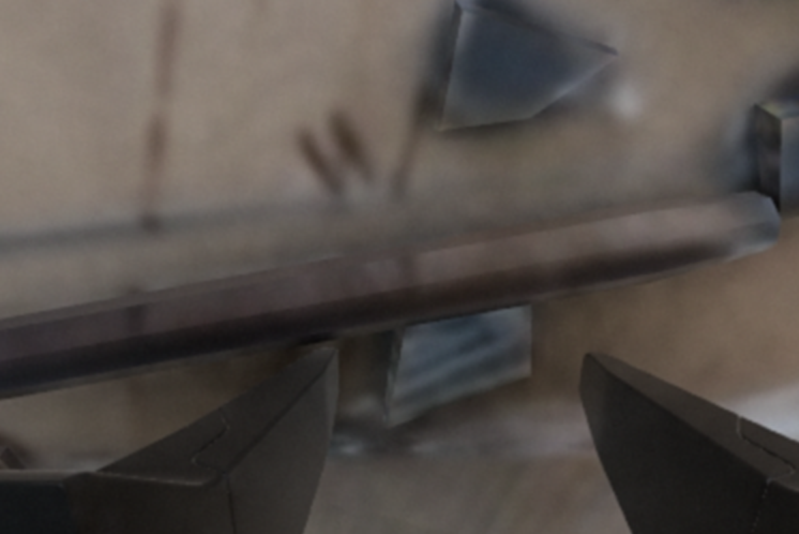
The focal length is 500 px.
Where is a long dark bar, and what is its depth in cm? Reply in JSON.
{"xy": [692, 224], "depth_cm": 9.1}
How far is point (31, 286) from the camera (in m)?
0.11
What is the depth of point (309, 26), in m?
0.09
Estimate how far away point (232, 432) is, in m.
0.07
